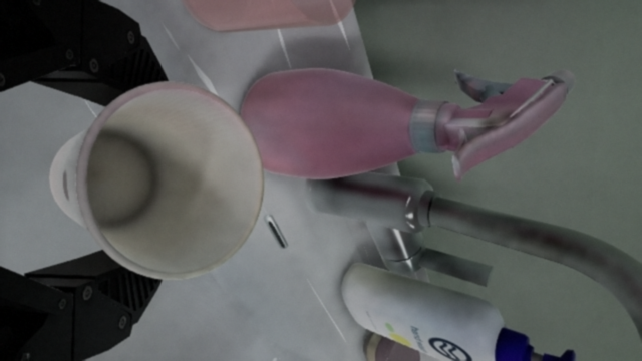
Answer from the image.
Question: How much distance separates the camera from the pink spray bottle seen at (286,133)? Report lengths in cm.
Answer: 25.3 cm

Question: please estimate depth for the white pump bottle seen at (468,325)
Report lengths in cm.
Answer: 32.2 cm

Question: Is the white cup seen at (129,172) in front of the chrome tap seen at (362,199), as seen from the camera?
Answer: Yes

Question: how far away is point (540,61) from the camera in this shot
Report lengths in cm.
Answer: 35.6 cm

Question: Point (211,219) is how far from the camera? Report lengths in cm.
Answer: 18.2 cm

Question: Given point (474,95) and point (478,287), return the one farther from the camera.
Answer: Point (478,287)

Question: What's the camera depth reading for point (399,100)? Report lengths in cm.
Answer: 22.8 cm

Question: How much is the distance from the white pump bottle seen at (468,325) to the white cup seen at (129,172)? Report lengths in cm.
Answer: 28.5 cm

